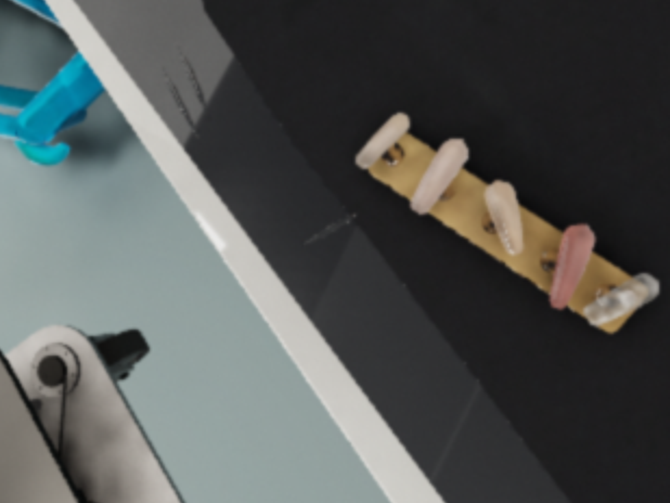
- What's the z-distance of the spot at (616, 50) from the camera, in cm?
- around 20.2 centimeters
- depth from camera for the wooden strip at (449, 198)
[cm]
- around 20.6 centimeters
- Report the point-to-point distance between the wooden strip at (449, 198) and the spot at (378, 35). [cm]
- around 7.7 centimeters
- Has the spot at (519, 63) got more than 40 centimeters of space between it and the camera?
- nope
- How far does the spot at (471, 434) sit from the spot at (547, 211), in cm?
- around 9.2 centimeters
